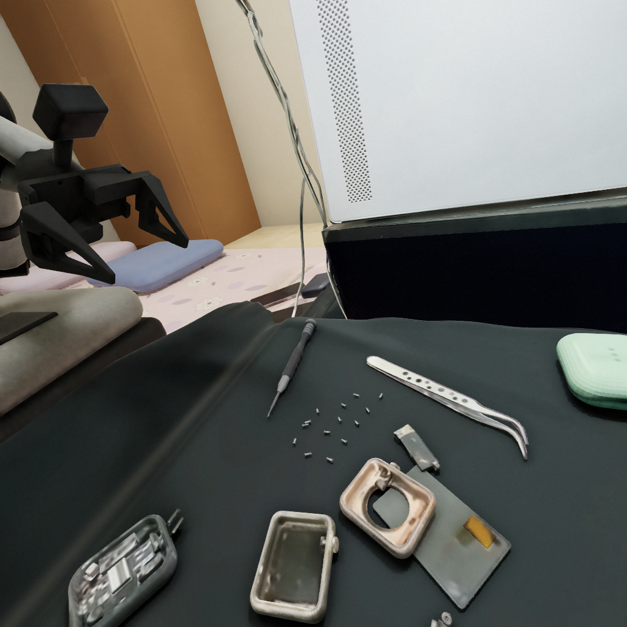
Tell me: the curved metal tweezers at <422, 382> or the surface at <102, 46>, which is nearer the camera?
curved metal tweezers at <422, 382>
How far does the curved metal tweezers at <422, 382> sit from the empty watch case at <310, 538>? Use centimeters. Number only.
11.8
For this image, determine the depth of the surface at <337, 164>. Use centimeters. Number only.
29.3
